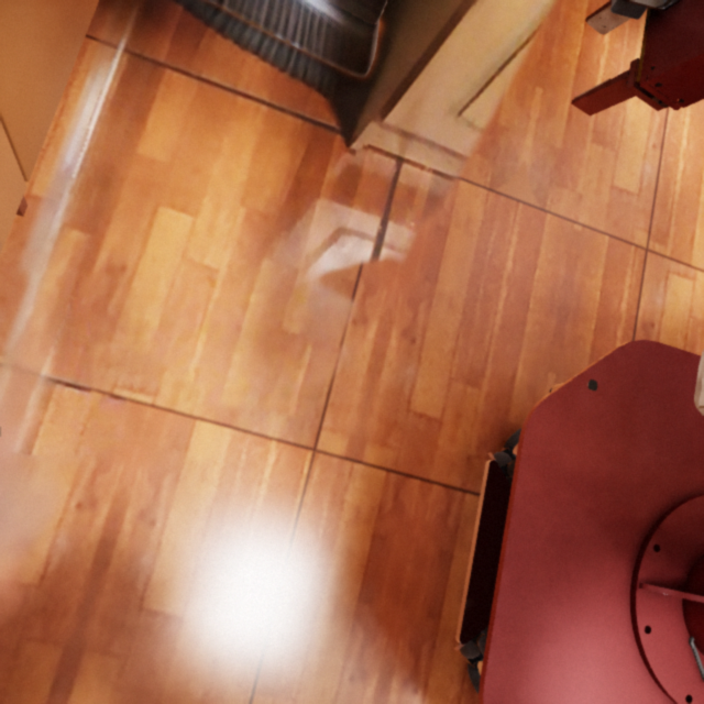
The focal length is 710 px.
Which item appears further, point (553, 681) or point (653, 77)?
point (553, 681)

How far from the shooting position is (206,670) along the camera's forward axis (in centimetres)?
85.9

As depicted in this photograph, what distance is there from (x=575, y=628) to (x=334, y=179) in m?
0.659

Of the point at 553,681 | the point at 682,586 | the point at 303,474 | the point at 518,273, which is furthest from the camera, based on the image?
the point at 518,273

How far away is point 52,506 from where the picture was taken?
0.842 metres

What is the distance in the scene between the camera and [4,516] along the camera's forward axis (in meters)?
0.827

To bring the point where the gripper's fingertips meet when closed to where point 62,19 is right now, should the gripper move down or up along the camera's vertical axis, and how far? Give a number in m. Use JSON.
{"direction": "up", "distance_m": 0.344}

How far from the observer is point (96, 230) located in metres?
0.912

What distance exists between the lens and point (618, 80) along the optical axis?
558 mm

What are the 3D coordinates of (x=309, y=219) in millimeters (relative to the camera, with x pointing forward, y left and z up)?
(997, 60, 187)

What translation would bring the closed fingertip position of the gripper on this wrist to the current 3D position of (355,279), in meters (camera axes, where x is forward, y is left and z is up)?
(0.928, -0.006, 0.100)

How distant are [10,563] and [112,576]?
11.5 centimetres

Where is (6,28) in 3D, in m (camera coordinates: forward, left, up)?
(0.594, 0.291, 0.272)

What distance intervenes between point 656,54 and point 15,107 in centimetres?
56.8

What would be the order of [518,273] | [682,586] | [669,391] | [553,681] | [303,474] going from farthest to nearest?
1. [518,273]
2. [303,474]
3. [669,391]
4. [682,586]
5. [553,681]

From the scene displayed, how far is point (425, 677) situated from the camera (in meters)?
0.932

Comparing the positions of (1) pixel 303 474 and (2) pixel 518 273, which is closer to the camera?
(1) pixel 303 474

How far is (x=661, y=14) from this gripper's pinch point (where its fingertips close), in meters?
0.564

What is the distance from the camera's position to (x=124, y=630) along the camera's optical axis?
2.760 ft

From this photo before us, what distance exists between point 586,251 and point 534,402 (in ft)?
0.869

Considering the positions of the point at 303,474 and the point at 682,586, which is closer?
the point at 682,586

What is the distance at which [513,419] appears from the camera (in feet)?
3.385

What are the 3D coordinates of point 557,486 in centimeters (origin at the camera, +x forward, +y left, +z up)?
(77.3, -22.4, -14.7)

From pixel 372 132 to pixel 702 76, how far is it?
23.84 inches

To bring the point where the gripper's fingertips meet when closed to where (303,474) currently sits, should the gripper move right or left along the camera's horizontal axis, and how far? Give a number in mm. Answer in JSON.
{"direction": "left", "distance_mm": 64}

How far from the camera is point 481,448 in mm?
1010

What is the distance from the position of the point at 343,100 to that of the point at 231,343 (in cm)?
40.4
